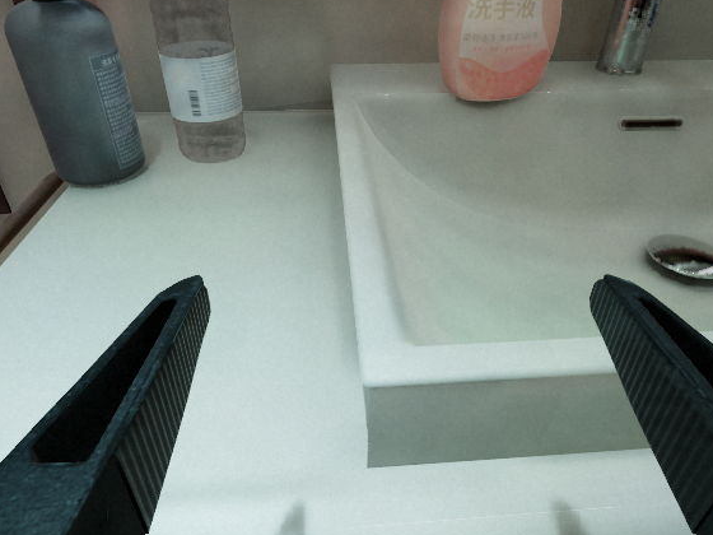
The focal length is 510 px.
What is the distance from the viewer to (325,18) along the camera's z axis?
51.8cm

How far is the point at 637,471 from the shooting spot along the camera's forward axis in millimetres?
218

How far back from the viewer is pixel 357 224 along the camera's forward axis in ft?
0.882

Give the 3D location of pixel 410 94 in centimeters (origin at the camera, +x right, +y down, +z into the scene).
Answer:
(4.8, -15.4, 44.8)

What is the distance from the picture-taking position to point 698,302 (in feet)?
1.276

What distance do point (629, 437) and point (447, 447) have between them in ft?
0.266

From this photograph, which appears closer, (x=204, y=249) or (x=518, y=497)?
(x=518, y=497)

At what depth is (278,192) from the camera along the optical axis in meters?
0.425

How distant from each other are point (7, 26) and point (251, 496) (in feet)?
1.217

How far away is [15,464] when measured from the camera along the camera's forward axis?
0.230 ft

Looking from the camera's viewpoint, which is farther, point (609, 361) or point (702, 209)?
point (702, 209)

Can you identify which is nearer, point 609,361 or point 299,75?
point 609,361

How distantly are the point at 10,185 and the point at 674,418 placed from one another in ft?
2.328

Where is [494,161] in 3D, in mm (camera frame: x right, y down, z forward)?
(127, -98, 463)

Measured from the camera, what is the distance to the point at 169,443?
93 millimetres

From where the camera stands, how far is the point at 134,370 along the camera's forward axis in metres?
0.099

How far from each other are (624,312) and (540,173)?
1.286ft
